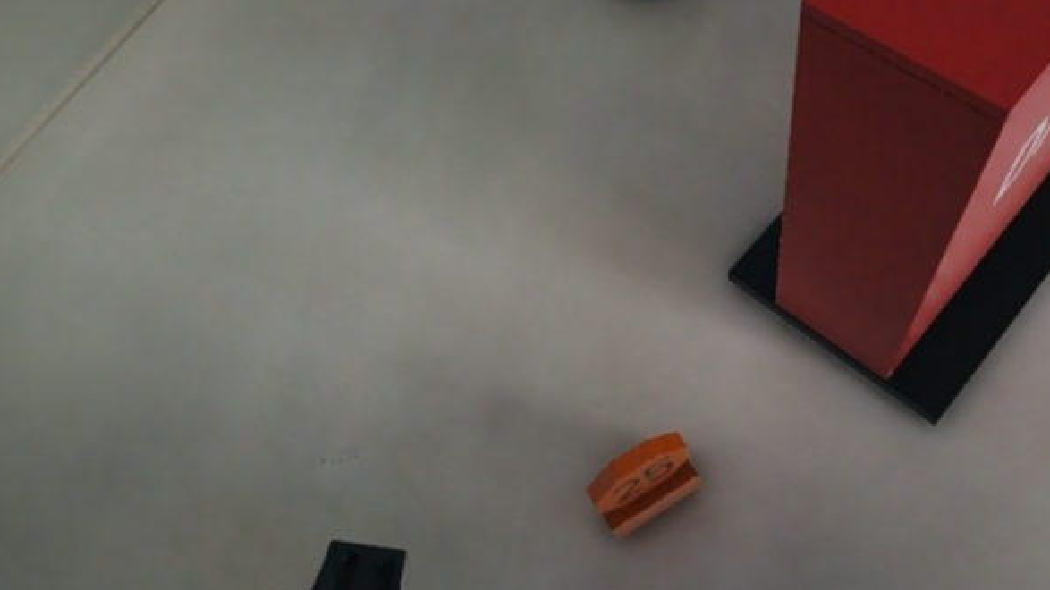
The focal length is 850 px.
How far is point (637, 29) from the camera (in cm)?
46.6
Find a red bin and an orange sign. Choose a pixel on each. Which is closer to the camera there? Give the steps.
Red bin: at (939, 229), depth ≈ 24.7 cm
Orange sign: at (652, 490), depth ≈ 33.6 cm
Depths: 24.7 < 33.6
Closer to the camera: red bin
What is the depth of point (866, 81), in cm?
21.9
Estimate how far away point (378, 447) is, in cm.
37.9
